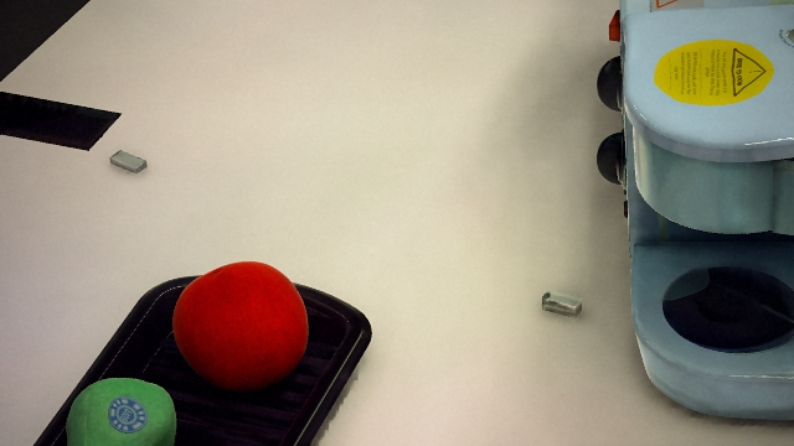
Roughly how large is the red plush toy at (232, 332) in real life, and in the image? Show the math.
Real span ≈ 7.9 cm
Edge pixels: (183, 357), (301, 298)
Span in pixels = √((301 - 183)² + (357 - 298)²) = 132 px
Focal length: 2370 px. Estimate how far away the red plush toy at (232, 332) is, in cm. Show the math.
Distance from the camera = focal length × real span / span in pixels = 2370 × 7.9 / 132 = 141.8 cm
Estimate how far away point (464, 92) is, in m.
1.709
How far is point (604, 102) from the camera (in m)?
1.442
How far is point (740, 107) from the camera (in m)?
1.295
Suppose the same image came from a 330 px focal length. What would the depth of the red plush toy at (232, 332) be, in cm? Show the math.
Distance from the camera = focal length × real span / span in pixels = 330 × 7.9 / 132 = 19.8 cm
